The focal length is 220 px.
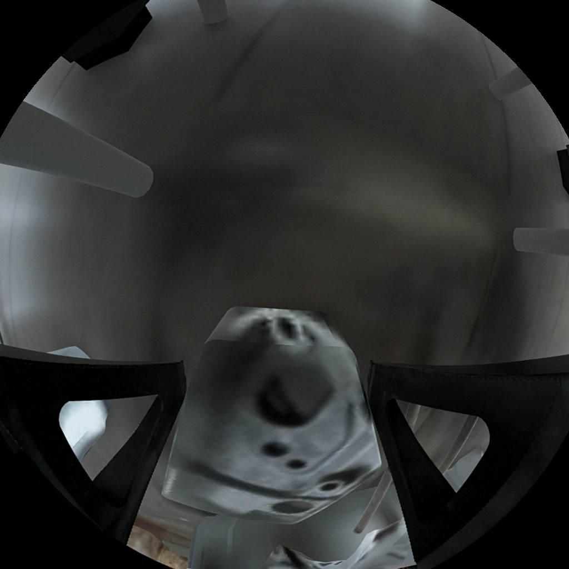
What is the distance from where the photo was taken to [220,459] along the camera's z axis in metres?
0.064

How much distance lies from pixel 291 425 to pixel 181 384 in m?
0.045

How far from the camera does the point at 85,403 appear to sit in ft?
0.236

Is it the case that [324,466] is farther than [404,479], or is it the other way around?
[324,466]

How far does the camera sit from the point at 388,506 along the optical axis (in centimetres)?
9.3

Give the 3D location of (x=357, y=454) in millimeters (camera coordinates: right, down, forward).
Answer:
(29, 67, 65)

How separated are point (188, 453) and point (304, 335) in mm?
68

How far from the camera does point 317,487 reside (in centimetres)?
7.0

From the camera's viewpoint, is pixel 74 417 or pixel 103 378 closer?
pixel 103 378

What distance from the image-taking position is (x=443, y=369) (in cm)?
3.9

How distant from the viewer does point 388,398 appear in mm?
57

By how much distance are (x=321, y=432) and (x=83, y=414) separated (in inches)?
4.75

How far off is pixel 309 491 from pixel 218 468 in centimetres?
4.5

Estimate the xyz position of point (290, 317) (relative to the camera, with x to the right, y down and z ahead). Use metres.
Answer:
(0.002, 0.011, 0.077)

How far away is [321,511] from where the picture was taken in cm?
10.1

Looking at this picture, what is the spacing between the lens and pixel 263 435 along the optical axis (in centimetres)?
6.1
